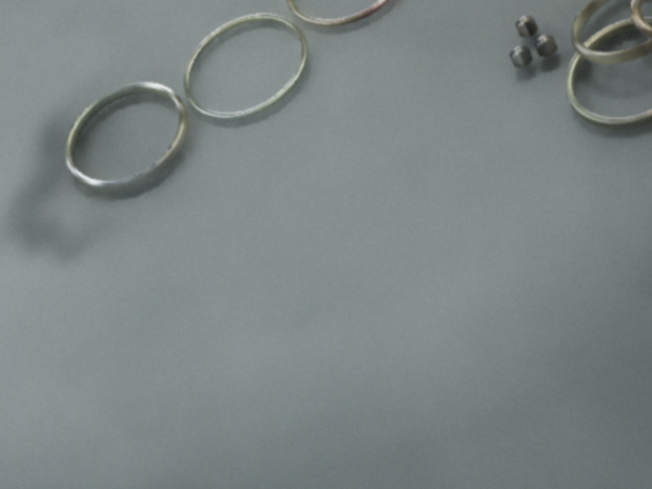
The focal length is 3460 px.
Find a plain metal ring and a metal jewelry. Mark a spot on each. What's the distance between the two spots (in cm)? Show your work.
Plain metal ring: at (163, 159), depth ≈ 51.0 cm
Metal jewelry: at (646, 27), depth ≈ 48.3 cm
Offset in the image plane ≈ 6.9 cm
Depth offset = 51.0 - 48.3 = 2.7 cm
Distance = √(offset in the image plane² + depth offset²) = √(6.9² + 2.7²) = 7.4 cm
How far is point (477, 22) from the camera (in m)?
0.504
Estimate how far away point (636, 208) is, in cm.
47.0
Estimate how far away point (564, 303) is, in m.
0.465
